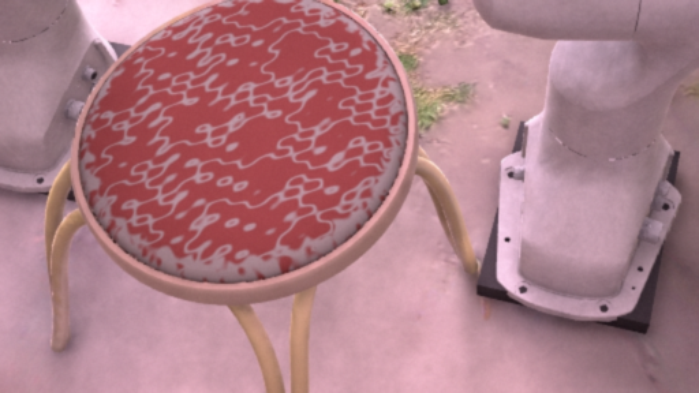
How far is the round patterned seat @ (215,167) from me, looking through this camera?
a. 55 cm
b. 85 cm
Answer: b
Is the point at (564,374) nearer the camera than the point at (120,225), or is it the reverse?
a. the point at (564,374)
b. the point at (120,225)
Answer: b
If I'm looking through this camera, how far away is the point at (475,103)?
a. 119 cm
b. 180 cm
c. 79 cm
Answer: a
Check whether the distance from the camera to the point at (602,231) is below 200 cm.
a. Yes
b. No
Answer: a
What distance is the point at (287,143) from the camera at?
a. 85 cm
b. 184 cm
c. 851 cm
d. 395 cm
Answer: a
Give the depth of the point at (628,347) relative to the camera.
a. 103 cm
b. 58 cm
Answer: a
Give me the range from the camera to the point at (36,164).
a. 343 cm
b. 116 cm
c. 199 cm
Answer: b
